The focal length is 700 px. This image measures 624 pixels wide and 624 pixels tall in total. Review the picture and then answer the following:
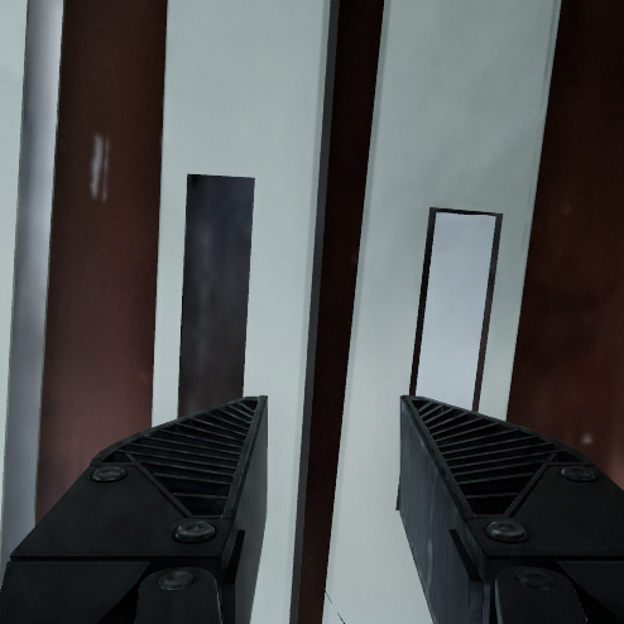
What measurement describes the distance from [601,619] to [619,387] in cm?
12.9

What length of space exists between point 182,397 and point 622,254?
0.414ft

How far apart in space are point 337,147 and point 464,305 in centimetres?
5.6

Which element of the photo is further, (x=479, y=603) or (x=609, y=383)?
(x=609, y=383)

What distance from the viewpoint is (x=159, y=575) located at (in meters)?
0.074

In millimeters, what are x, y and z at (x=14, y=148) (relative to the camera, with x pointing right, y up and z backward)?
(-77, 42, -181)

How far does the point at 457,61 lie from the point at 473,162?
24 mm

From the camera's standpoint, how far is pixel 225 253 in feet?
0.640

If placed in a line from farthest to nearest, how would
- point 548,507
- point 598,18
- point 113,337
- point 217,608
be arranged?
point 113,337 → point 598,18 → point 548,507 → point 217,608

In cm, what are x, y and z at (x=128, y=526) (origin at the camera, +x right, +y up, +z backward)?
(-2.2, -2.6, -8.5)

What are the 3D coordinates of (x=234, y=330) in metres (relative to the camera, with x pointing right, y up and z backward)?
(-0.022, -0.005, -0.197)

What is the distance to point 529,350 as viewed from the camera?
188 mm

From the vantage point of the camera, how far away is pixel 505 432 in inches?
4.78

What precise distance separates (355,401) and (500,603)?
10.9 centimetres

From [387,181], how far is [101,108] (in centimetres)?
8.6

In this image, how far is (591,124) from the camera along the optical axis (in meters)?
0.179

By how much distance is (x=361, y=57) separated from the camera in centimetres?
18.5

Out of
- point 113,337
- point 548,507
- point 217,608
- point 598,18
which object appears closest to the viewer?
point 217,608

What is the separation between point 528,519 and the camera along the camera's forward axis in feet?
0.285

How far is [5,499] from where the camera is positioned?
214 millimetres

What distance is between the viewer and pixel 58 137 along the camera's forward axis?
7.83 inches

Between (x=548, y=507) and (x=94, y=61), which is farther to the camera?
(x=94, y=61)

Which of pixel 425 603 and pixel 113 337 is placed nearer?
pixel 425 603
